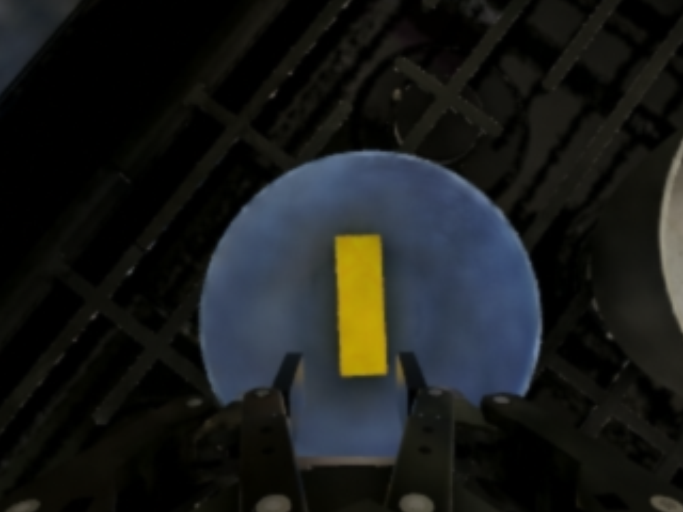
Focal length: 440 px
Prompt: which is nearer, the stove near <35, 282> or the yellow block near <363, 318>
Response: The yellow block

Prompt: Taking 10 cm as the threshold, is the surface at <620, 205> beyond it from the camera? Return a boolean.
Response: True

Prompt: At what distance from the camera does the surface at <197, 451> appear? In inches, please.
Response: Approximately 4.8 in

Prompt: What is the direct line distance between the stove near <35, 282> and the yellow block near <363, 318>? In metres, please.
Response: Approximately 0.219 m

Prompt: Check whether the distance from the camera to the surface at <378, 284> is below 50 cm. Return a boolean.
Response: True

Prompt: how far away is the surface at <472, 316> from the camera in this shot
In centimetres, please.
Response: Approximately 26.6 cm

